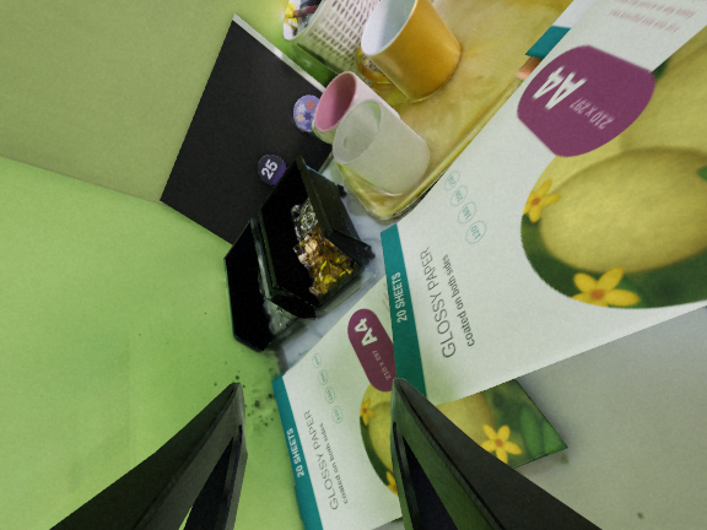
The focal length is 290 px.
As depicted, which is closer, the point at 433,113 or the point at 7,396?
the point at 7,396

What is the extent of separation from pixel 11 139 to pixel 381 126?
59.7 centimetres

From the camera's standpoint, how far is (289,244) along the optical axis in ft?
1.613

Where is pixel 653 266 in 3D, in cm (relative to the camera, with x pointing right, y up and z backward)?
(13.5, -0.1, -15.2)

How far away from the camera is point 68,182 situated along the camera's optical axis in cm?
47.5

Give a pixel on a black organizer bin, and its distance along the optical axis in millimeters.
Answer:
[292,185], 492 millimeters

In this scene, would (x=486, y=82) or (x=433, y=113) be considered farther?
(x=433, y=113)

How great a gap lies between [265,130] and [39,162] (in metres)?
0.399

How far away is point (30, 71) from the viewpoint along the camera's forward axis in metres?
0.376

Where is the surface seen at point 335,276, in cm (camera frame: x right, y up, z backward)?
(-3.2, -1.7, -43.5)

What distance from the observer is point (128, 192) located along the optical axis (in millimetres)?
548

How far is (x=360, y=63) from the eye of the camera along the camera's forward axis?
0.422 metres

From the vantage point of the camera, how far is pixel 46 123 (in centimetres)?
42.1

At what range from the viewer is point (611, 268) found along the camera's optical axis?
0.543ft

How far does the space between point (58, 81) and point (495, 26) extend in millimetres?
619

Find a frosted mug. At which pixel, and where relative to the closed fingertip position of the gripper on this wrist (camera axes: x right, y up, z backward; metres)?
(389, 155), offset (0.050, 0.170, -0.255)

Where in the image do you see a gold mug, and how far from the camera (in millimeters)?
(417, 53), 358 millimeters

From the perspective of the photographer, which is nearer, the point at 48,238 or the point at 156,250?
the point at 48,238

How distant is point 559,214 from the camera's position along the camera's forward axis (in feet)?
0.660

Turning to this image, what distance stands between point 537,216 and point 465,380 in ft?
0.403
